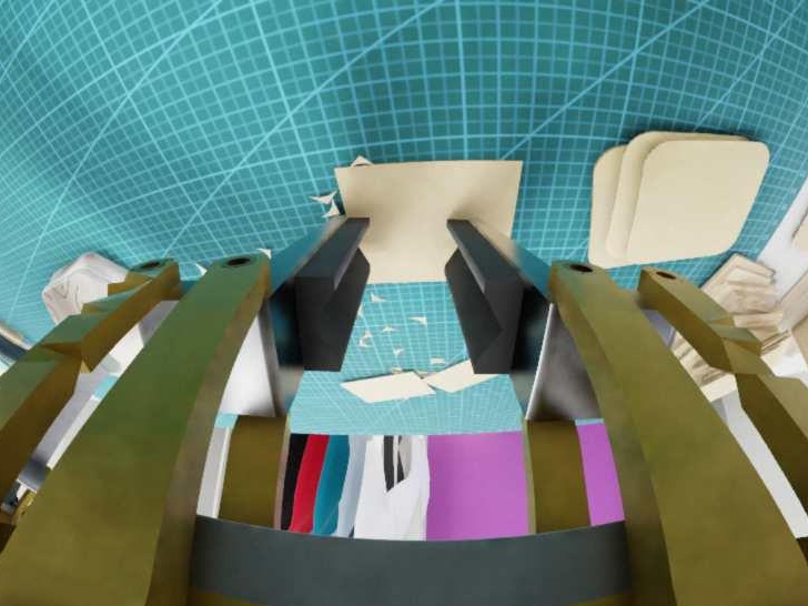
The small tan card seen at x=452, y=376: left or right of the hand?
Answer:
Right.
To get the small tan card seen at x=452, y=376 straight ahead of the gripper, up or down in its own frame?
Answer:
Down.
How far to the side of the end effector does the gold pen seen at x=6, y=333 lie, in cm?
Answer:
Left 37.3 cm.
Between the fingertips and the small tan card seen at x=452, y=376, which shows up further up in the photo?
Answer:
The fingertips.
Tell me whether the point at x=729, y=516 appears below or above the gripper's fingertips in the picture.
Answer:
Below.
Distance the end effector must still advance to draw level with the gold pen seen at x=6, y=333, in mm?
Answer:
46 mm.
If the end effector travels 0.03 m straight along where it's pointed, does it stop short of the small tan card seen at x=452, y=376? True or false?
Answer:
True.
